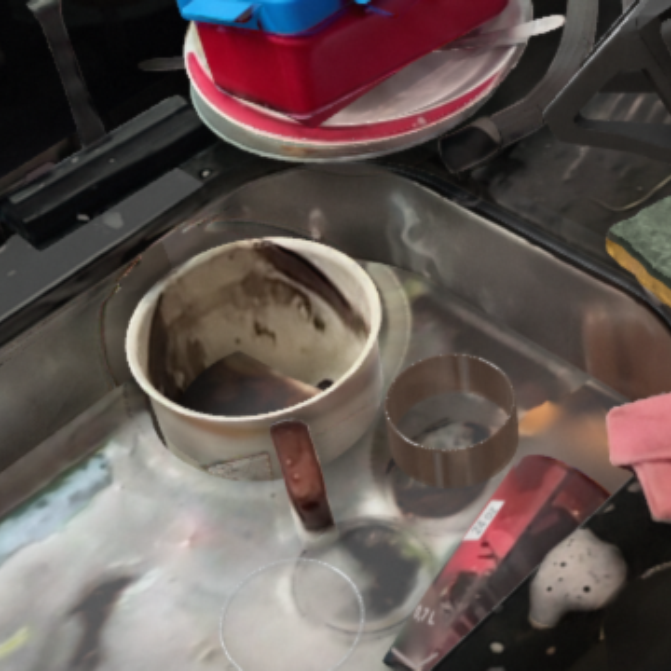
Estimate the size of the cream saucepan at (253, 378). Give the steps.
Physical size ~ 15.7 cm
Edge pixels: (126, 338), (374, 416)
Size in pixels = sqrt((374 - 126)**2 + (416 - 338)**2) = 260 px
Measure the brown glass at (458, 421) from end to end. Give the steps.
Physical size ~ 7.6 cm
Edge pixels: (385, 421), (518, 421)
Size in pixels = 518 - 385 = 133 px
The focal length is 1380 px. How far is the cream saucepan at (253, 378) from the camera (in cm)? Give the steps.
Depth = focal length * physical size / size in pixels = 1380 * 15.7 / 260 = 83.3 cm
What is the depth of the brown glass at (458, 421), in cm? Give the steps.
Depth = focal length * physical size / size in pixels = 1380 * 7.6 / 133 = 78.9 cm
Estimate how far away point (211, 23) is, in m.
0.797
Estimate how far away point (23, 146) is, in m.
0.901
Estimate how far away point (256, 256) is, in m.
0.884
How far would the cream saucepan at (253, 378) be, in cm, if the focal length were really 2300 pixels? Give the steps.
Depth = focal length * physical size / size in pixels = 2300 * 15.7 / 260 = 138.9 cm
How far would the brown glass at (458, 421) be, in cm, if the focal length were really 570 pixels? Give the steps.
Depth = focal length * physical size / size in pixels = 570 * 7.6 / 133 = 32.6 cm
